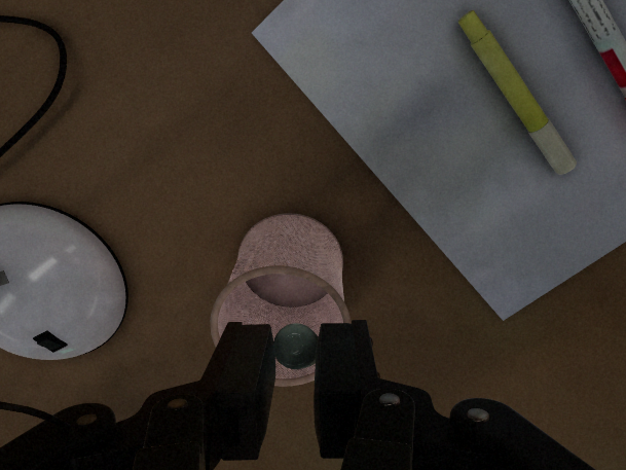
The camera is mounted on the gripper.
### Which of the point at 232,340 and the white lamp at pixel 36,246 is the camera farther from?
The white lamp at pixel 36,246

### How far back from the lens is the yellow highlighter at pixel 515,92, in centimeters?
33.8 centimeters

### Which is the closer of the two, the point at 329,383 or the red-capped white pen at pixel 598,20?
The point at 329,383

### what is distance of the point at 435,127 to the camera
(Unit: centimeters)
36.2 centimeters

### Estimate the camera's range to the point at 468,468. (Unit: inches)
4.1 inches

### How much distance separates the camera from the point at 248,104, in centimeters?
36.2 centimeters

